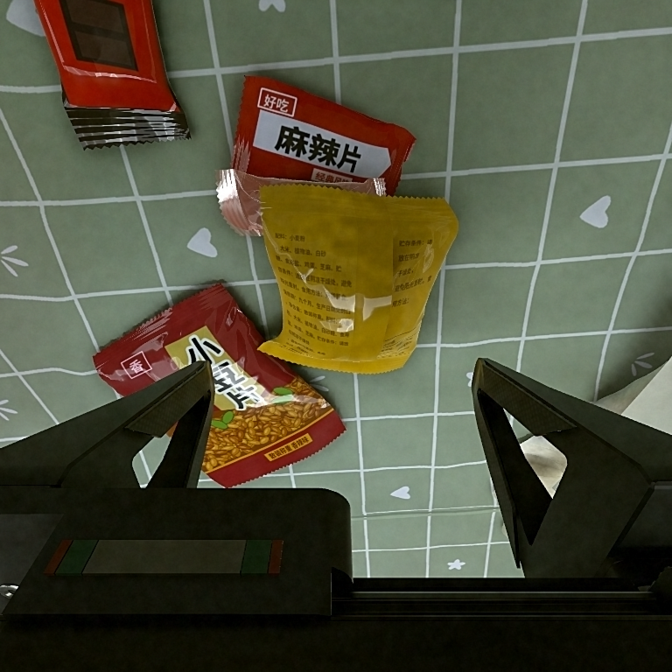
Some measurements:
**Between the chocolate bar at pixel [91, 70] and point [184, 214], which is further from where the shot was taken?**
Point [184, 214] is deeper.

**Tell which is farther away: the yellow snack packet at pixel [361, 307] or point [313, 423].**
Point [313, 423] is further away.

**Camera distance of point [638, 14], in cm?**
That's 16.3 centimetres.

**How far is point [350, 311] from me, looking through this camera, in cm?**
Looks like 18.1 centimetres.

